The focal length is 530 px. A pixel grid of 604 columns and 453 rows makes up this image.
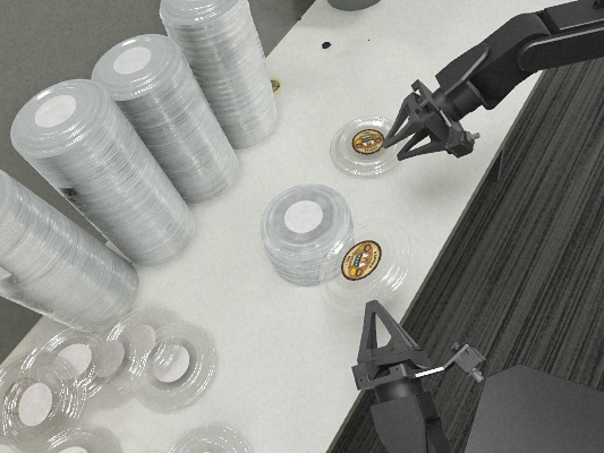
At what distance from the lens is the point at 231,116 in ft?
3.497

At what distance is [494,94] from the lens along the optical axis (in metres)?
0.752

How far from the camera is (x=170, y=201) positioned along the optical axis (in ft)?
3.091

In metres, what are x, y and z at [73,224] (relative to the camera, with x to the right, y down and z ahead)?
(-0.365, -0.003, 0.846)

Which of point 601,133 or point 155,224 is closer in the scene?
point 155,224

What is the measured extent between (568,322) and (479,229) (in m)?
0.387

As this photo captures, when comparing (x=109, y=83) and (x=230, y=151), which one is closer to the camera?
(x=109, y=83)

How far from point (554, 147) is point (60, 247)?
1677 mm

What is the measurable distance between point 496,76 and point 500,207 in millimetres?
1140

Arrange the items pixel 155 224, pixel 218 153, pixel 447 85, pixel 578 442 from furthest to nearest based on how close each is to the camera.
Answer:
pixel 578 442
pixel 218 153
pixel 155 224
pixel 447 85

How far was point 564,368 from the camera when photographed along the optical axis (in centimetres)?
147.4

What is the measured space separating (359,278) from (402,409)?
0.179 metres

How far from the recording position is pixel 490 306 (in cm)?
161.1

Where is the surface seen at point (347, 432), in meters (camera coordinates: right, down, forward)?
(0.126, 0.574, 1.492)

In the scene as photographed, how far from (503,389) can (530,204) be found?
74.7 cm

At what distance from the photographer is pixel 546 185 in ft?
5.910

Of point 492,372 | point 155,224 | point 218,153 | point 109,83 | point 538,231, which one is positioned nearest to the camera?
point 109,83

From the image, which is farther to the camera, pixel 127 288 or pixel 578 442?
pixel 578 442

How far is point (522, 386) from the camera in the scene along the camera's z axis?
124.6 centimetres

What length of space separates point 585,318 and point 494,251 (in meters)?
0.317

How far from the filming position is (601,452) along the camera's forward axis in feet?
3.755

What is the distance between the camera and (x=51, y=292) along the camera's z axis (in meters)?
0.810

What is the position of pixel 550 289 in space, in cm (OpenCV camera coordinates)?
(73.9, 18.7, 160.4)
